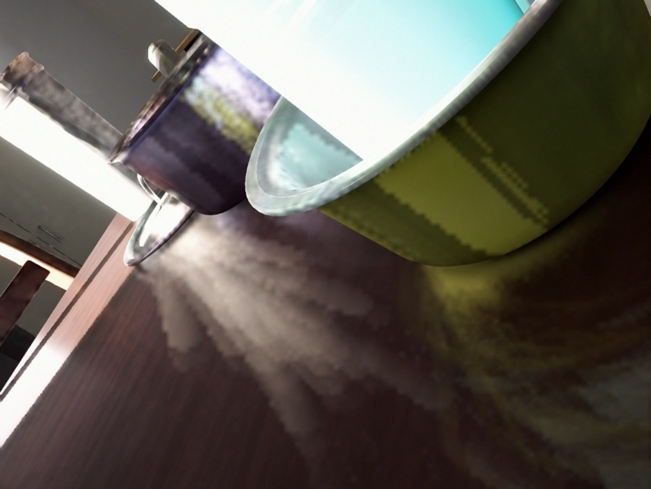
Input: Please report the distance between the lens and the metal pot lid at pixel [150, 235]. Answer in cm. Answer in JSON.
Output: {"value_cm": 57.5}
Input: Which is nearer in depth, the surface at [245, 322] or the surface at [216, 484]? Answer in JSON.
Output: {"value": "surface at [216, 484]"}
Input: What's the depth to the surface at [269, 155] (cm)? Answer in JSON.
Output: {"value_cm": 20.7}
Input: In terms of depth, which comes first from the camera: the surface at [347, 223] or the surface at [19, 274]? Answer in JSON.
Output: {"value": "surface at [347, 223]"}
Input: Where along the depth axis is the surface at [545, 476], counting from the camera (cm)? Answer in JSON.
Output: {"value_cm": 12.8}
